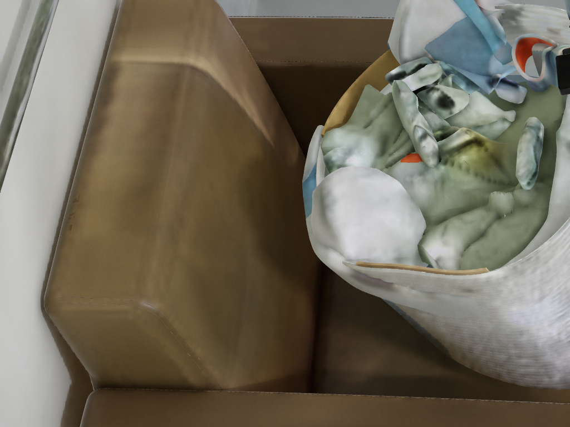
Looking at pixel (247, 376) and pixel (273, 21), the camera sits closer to pixel (247, 376).
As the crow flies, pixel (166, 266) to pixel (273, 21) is 0.59 metres.
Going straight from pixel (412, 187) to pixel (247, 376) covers 0.30 metres.
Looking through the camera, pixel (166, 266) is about 1.56 metres away.
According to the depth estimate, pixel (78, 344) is 1.56 metres from the camera.
